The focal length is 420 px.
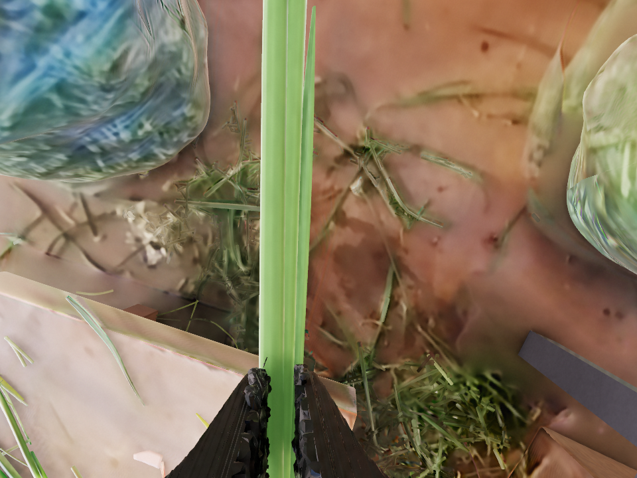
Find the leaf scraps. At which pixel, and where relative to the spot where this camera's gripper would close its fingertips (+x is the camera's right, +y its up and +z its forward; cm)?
(389, 439), offset (11.9, -28.0, 57.5)

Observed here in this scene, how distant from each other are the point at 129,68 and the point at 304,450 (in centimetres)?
45.4

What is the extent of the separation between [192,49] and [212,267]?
332 millimetres

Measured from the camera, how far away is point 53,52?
1.112ft

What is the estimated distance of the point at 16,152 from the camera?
1.532 feet

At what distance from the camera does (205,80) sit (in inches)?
24.24

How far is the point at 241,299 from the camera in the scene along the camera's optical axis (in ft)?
2.261

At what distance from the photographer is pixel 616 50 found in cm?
49.5

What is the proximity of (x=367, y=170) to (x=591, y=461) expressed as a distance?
51.3cm

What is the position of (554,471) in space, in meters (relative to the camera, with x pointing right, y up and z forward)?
(0.323, -0.320, 0.601)

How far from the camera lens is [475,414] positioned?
2.170 feet

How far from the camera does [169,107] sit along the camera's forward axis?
565mm

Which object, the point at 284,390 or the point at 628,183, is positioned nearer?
the point at 284,390

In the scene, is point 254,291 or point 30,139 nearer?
point 30,139

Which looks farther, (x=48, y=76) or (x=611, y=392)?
(x=611, y=392)

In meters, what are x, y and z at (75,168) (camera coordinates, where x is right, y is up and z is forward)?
(-0.338, 0.098, 0.564)

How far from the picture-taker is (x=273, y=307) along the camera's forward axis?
9.4 centimetres

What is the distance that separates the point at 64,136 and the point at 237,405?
19.79 inches
